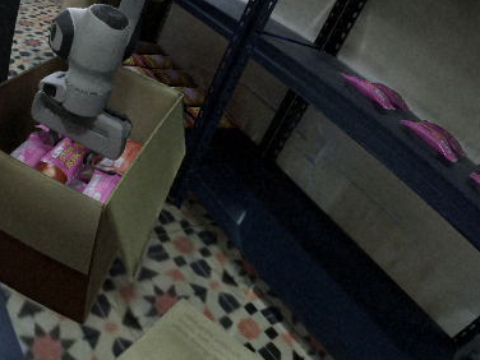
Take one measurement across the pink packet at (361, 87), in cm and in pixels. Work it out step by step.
True span: about 14.1 cm
Edges: (339, 72), (395, 109)
Span in pixels = sqrt((395 - 339)^2 + (109 - 72)^2) = 67 px
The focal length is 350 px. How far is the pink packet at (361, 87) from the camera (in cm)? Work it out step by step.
Depth = focal length * true span / span in pixels = 350 * 14.1 / 67 = 73.7 cm
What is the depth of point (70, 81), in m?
0.506
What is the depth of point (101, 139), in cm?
57.9
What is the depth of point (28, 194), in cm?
42.0
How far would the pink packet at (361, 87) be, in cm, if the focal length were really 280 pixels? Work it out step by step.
Depth = focal length * true span / span in pixels = 280 * 14.1 / 67 = 58.9 cm
